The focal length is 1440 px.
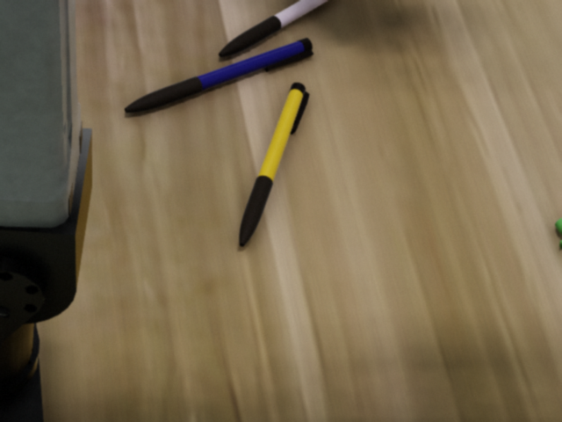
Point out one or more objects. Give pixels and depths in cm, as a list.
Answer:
- white pen [256,32]: 96.4 cm
- blue pen [262,60]: 94.8 cm
- yellow pen [296,92]: 93.2 cm

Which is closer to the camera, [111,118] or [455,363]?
[455,363]

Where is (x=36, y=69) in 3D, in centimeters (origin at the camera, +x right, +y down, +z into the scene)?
(-9.6, -5.6, 56.5)

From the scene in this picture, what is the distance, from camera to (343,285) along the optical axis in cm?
84.4

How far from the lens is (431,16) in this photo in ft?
3.368

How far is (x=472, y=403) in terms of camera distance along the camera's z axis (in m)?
0.803

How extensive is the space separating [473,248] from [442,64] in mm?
166

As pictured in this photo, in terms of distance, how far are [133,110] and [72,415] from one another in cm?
22.7

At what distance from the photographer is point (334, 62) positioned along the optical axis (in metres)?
0.974

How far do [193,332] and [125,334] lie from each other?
1.51 inches

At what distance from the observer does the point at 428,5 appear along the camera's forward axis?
3.392 ft

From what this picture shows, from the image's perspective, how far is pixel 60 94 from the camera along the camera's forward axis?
0.580 m

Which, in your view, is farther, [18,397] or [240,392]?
[240,392]

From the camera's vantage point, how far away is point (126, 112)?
2.973 ft

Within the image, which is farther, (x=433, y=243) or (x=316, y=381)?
(x=433, y=243)

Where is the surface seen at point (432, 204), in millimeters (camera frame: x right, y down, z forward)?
(95, -4, 901)

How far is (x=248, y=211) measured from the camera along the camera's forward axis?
0.856 meters

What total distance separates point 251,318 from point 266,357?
0.090 feet
